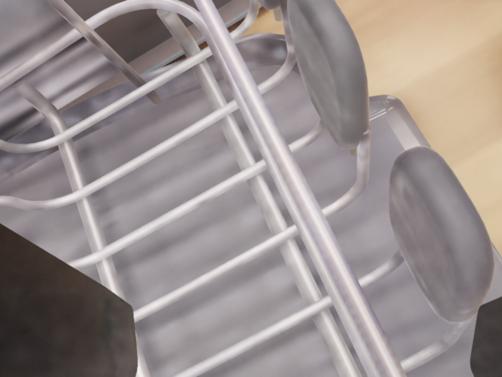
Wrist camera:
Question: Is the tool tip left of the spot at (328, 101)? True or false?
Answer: True

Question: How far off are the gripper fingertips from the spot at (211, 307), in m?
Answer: 0.176 m

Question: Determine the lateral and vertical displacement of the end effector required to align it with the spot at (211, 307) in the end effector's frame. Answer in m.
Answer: 0.027 m left and 0.096 m down

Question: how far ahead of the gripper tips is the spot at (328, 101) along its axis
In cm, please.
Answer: 10.5 cm

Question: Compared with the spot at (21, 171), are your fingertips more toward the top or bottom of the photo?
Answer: Bottom

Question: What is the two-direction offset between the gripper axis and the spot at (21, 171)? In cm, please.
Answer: 12.5 cm left and 6.6 cm down

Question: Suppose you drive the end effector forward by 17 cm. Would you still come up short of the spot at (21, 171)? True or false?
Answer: True

